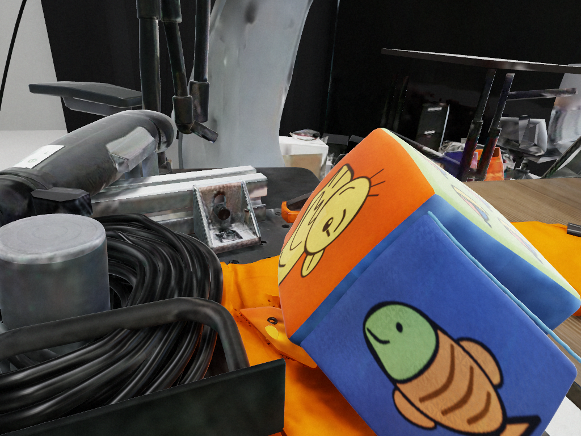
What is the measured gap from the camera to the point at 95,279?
0.554 feet

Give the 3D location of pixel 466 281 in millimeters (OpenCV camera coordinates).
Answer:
(50, 18, 112)

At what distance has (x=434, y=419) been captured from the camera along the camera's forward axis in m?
0.120

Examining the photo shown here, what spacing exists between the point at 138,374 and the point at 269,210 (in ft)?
0.751

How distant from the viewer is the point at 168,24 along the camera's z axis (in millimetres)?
445

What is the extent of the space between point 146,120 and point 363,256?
0.900 ft

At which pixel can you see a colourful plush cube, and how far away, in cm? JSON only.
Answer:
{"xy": [450, 343], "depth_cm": 11.5}

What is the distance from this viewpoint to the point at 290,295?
0.502 feet

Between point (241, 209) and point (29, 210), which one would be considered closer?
point (29, 210)

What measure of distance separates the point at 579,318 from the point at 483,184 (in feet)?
1.065

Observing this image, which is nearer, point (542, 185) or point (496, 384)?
point (496, 384)

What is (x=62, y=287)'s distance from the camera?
6.19 inches

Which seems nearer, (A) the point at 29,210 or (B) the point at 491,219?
(B) the point at 491,219

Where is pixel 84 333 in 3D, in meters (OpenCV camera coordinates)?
(-0.076, 0.043, 0.145)

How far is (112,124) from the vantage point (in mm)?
303

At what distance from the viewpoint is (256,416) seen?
0.423 feet

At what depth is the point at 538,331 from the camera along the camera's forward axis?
111 millimetres

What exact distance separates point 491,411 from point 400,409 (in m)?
0.026
